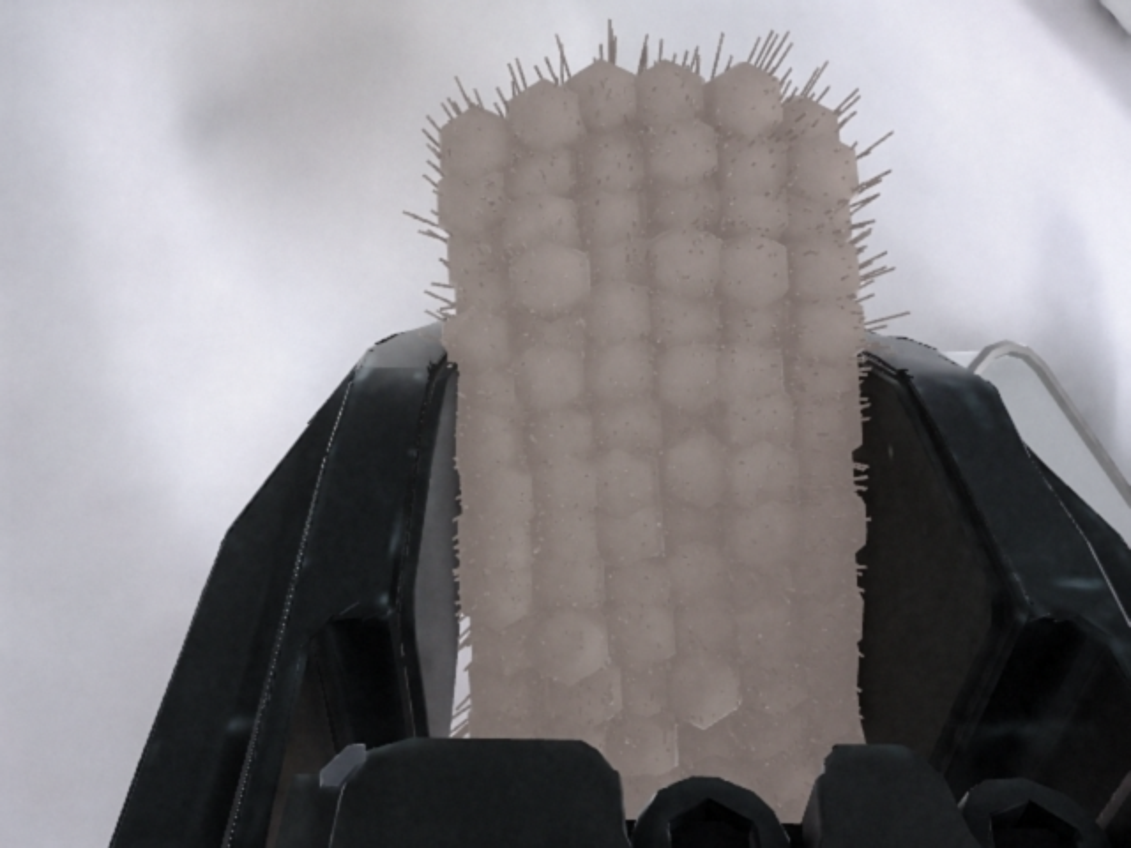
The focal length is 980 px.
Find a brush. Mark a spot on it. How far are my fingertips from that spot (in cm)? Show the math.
Where the fingertips would meet: at (635, 334), depth ≈ 10.9 cm
Brush: at (642, 341), depth ≈ 8.5 cm
Ahead = object depth - fingertip depth = 8.5 - 10.9 = -2.4 cm
Right of the fingertips ≈ -0.1 cm
Down from the fingertips ≈ 0.3 cm
Distance = √(ahead² + right² + down²) = √((-2.4)² + (-0.1)² + 0.3²) = 2.4 cm
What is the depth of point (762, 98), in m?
0.08
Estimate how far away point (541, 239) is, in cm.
8.3
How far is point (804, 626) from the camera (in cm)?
8.5
